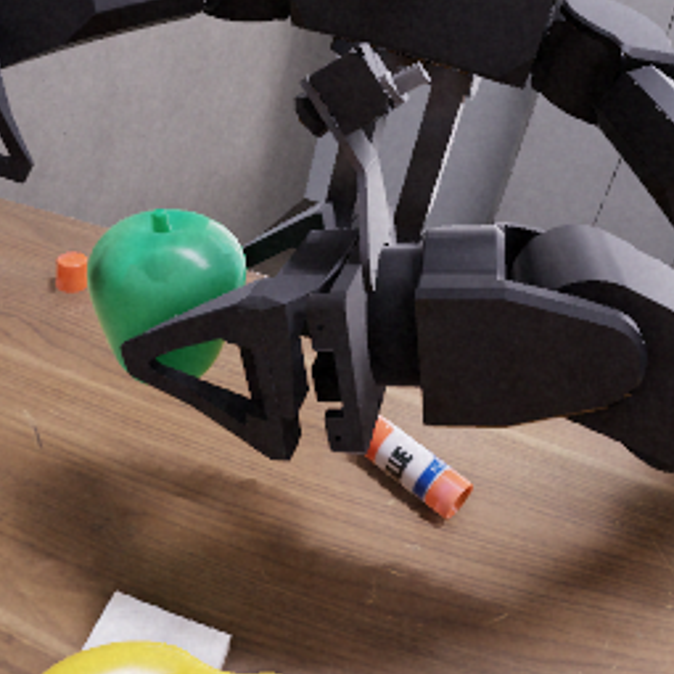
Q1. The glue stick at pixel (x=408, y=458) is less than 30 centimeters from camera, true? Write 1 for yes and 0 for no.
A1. 0

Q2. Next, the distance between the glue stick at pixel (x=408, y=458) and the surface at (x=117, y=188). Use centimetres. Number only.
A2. 131.4

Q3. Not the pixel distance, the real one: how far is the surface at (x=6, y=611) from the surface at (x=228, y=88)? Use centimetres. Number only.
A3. 187.0

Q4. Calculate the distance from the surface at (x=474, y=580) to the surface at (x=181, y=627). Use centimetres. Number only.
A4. 16.7

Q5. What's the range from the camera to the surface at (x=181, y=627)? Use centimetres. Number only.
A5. 25.2

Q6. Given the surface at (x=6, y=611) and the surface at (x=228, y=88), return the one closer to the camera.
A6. surface at (x=6, y=611)

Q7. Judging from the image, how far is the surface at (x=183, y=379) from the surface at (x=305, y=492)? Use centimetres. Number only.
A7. 14.6

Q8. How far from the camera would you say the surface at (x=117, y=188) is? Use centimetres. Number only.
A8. 146.0

